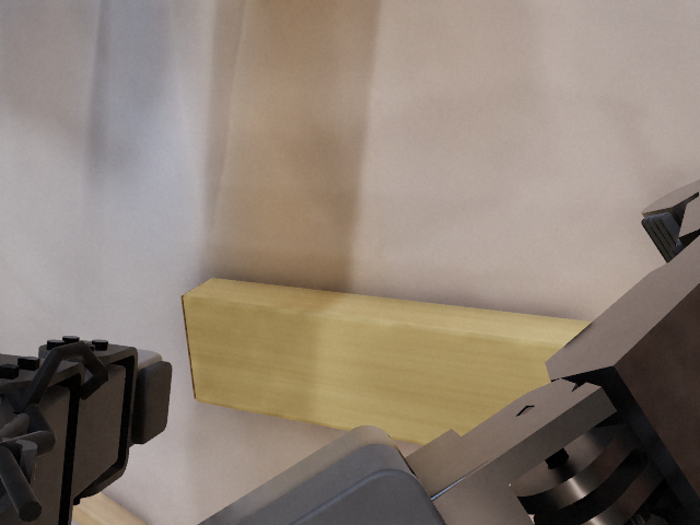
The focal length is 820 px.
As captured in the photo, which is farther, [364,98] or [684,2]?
[364,98]

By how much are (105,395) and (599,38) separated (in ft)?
0.55

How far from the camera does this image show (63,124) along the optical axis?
0.34 metres

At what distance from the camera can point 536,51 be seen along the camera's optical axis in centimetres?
24.8

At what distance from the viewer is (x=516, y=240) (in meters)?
0.27

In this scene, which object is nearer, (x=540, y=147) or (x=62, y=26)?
(x=540, y=147)

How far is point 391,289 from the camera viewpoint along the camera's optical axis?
29.6cm

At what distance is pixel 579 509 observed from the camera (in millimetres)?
105

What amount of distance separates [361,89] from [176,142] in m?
0.08

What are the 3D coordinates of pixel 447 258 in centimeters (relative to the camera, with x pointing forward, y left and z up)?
(28.2, -3.4, 0.1)

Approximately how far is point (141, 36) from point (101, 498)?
22.2 cm

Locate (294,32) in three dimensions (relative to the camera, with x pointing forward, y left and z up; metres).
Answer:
(0.280, 0.019, 0.078)

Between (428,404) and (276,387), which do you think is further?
(276,387)

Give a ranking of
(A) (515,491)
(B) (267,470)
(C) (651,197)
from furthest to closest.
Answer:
(B) (267,470) → (C) (651,197) → (A) (515,491)

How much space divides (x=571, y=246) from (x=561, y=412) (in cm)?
17.3

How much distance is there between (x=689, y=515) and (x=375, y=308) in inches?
7.27

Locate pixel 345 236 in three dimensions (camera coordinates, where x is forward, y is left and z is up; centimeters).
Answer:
(29.7, 0.2, 0.9)

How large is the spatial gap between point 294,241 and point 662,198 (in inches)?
5.50

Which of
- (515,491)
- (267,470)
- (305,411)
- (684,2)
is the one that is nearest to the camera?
(515,491)

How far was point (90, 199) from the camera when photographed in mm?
343

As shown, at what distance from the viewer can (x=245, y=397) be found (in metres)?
0.31

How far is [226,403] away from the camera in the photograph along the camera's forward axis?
0.32 meters

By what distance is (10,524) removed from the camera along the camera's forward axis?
0.11 metres
